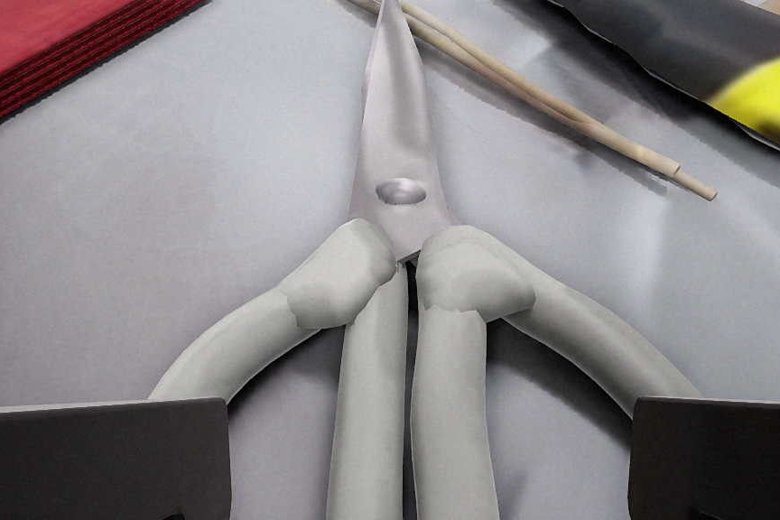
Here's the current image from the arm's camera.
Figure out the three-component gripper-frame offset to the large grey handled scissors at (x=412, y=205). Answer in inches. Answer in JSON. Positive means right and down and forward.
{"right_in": -0.1, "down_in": -0.9, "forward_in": 2.1}
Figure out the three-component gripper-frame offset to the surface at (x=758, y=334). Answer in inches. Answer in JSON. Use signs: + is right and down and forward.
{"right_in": 2.5, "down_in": 0.0, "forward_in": 1.8}
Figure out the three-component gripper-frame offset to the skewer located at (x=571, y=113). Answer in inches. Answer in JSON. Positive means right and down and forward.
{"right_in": 1.4, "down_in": -1.7, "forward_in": 3.3}
